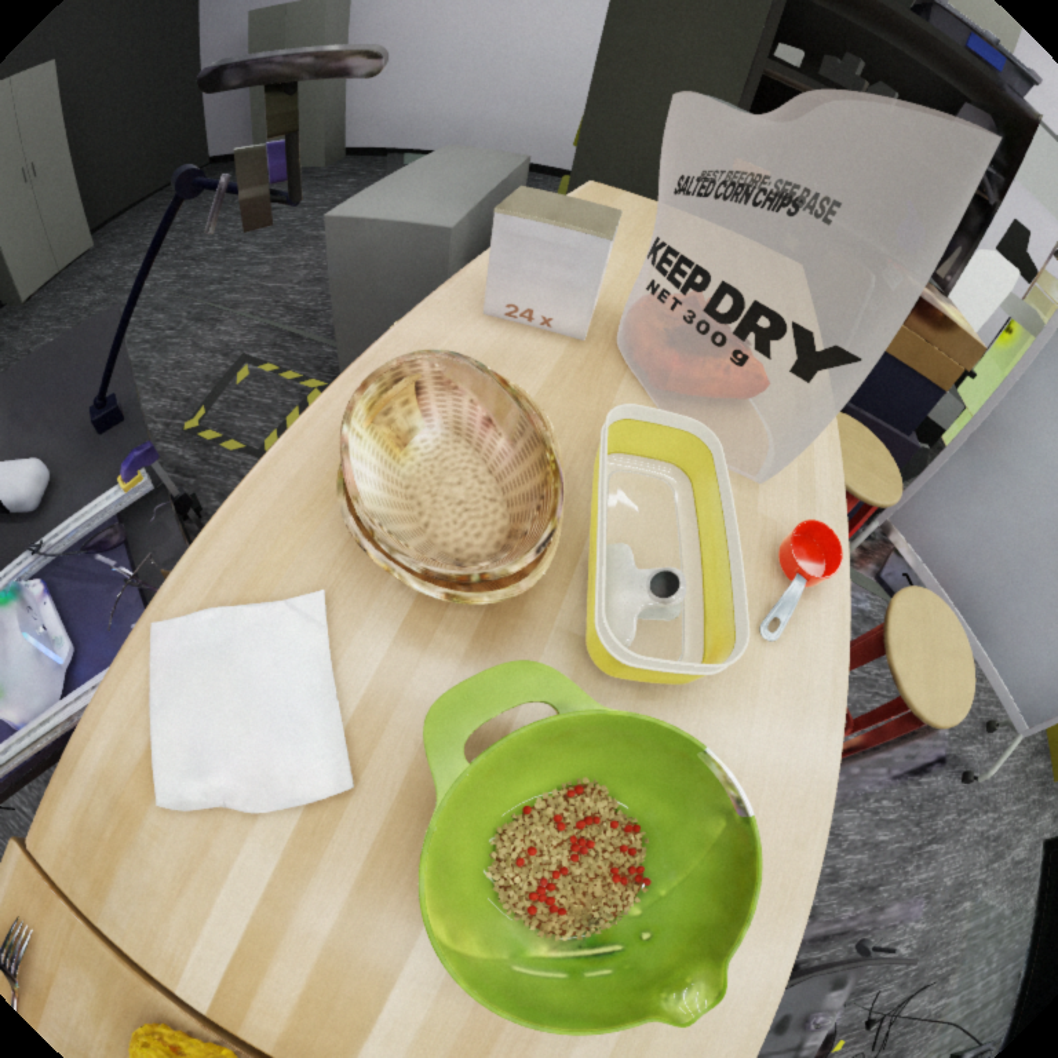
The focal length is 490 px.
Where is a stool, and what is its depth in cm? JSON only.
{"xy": [923, 617], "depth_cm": 82.7}
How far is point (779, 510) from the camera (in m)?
0.474
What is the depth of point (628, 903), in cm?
24.8
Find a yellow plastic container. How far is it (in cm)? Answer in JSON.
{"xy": [659, 478], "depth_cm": 46.6}
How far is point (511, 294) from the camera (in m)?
0.547
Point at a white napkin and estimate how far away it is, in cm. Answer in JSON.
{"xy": [212, 674], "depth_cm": 29.5}
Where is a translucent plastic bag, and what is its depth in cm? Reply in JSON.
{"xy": [759, 230], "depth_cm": 35.3}
